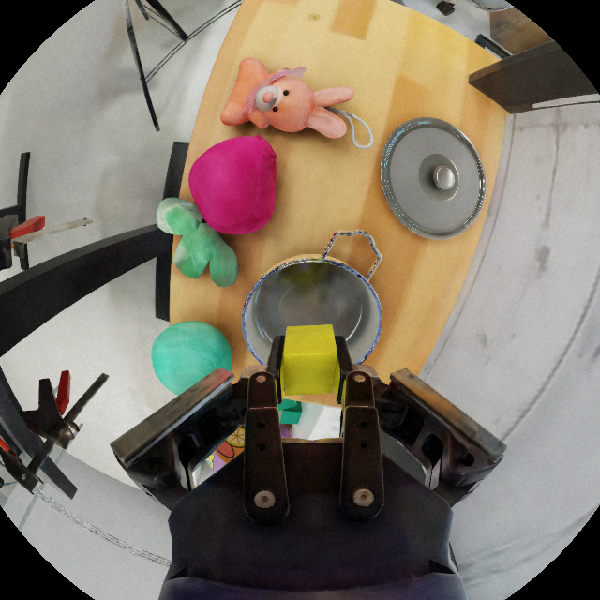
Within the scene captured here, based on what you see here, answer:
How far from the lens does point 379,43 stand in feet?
0.37

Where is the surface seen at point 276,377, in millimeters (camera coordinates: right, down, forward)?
(-11, 36, 112)

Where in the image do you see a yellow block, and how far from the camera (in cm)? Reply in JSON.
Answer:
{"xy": [314, 349], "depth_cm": 12.5}

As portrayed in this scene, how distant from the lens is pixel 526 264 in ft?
0.40

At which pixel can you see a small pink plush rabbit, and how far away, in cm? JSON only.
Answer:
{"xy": [303, 111], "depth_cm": 12.1}

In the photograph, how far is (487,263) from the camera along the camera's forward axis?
0.16 meters

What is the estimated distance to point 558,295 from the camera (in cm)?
9.5

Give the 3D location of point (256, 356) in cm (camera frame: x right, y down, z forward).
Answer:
(-3.2, 4.2, 18.0)

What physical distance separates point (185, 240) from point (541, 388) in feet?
0.86

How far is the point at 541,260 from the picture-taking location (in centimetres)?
11.0

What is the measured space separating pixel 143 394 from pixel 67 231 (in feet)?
2.79

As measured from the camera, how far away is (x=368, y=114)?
0.464 feet

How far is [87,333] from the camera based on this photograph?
2.935ft

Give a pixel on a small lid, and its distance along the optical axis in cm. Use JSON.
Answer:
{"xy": [427, 202], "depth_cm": 16.2}

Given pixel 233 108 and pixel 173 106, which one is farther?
pixel 173 106

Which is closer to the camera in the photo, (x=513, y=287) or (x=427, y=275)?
(x=513, y=287)

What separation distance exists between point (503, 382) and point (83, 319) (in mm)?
1370

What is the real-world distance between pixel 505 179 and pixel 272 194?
0.19 metres

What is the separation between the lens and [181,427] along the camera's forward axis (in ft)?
0.25

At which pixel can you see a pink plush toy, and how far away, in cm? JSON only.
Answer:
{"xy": [228, 168], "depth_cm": 11.7}

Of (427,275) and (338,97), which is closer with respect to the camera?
(338,97)
